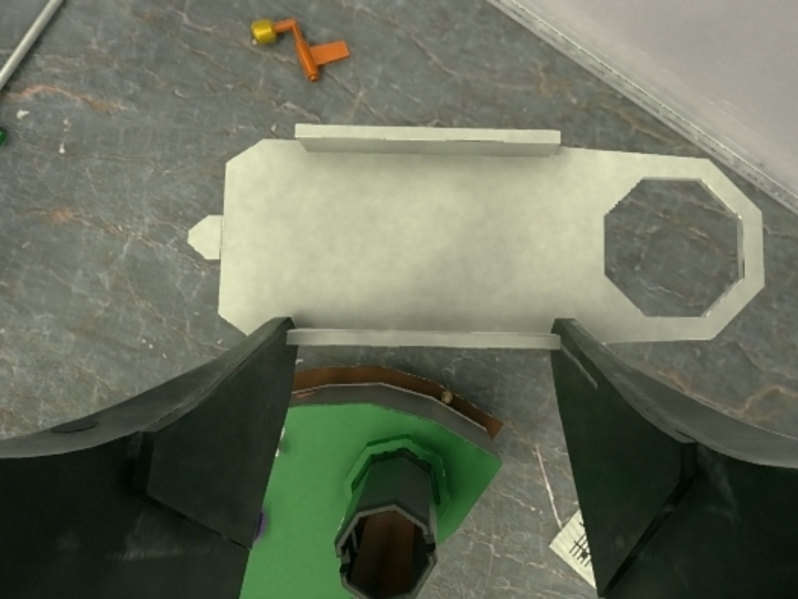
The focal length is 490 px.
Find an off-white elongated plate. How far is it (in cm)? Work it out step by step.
Location: (457, 220)
Endpoints: (188, 232), (762, 242)
Size in the image = √((762 - 188)² + (242 - 232)²) = 574 px
Physical size ≈ 18.2 cm
Distance = focal length × physical size / size in the image = 490 × 18.2 / 574 = 15.5 cm
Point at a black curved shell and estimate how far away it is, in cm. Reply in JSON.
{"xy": [407, 404], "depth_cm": 31.7}
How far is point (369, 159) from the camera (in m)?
0.157
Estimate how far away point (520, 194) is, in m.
0.158
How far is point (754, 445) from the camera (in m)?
0.069
